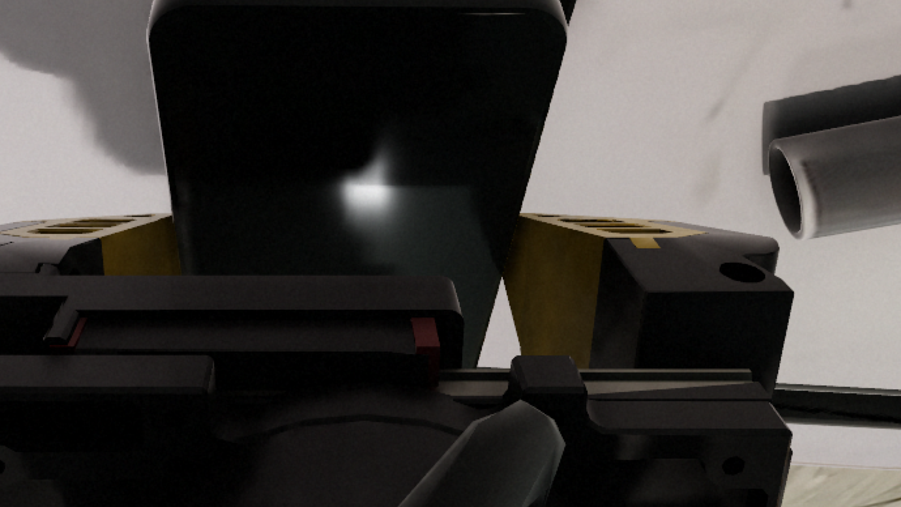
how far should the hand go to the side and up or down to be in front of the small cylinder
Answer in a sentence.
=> To line the gripper up with the small cylinder, it should move 11.3 cm to the right and 1.3 cm up.
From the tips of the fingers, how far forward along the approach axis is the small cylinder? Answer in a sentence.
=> The approach-axis offset between the TCP and the small cylinder is 1.3 cm.
